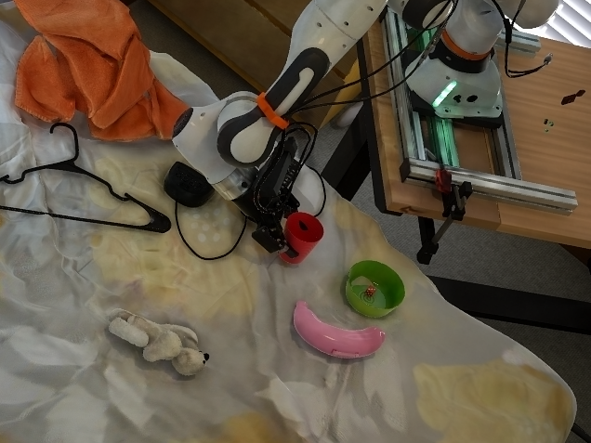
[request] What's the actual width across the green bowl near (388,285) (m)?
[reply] 0.12 metres.
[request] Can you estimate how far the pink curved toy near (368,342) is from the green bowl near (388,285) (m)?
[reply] 0.21 metres.
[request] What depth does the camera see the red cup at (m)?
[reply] 2.67 metres.
